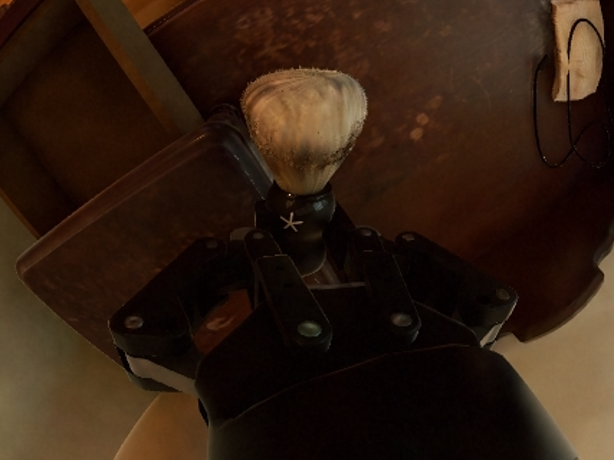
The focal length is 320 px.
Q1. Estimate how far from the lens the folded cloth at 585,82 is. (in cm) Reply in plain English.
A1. The folded cloth at 585,82 sits about 30 cm away.

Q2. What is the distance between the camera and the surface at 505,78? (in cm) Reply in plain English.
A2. Estimated at 30 cm.

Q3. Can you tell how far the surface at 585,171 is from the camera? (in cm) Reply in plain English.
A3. Depth: 41 cm.

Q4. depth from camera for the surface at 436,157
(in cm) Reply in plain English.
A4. Close to 34 cm.

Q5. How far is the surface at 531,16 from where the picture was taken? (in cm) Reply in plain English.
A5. It's 26 cm away.

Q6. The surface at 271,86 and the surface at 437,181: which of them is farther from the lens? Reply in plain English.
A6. The surface at 437,181 lies farther out.

